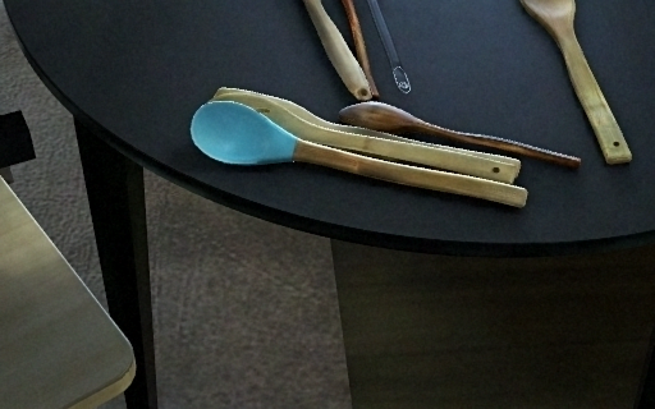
Query: Estimate, in the real 3D scene, the distance from the blue-headed spoon seen at (210, 123) to the wooden utensil seen at (583, 83). Use millimeters. Leave out the unit.
Result: 369
Query: What's the distance to the blue-headed spoon seen at (210, 123) from the camera position? Use millimeters. Leave out the unit.
Result: 1092
Query: How much is the distance from the brown spoon seen at (403, 123) to the spot at (475, 336)? Use millimeters. Leave out the unit.
Result: 863
Query: Depth estimate for the wooden utensil seen at (583, 83), please. Use millimeters. Leave out the unit.
Result: 1177
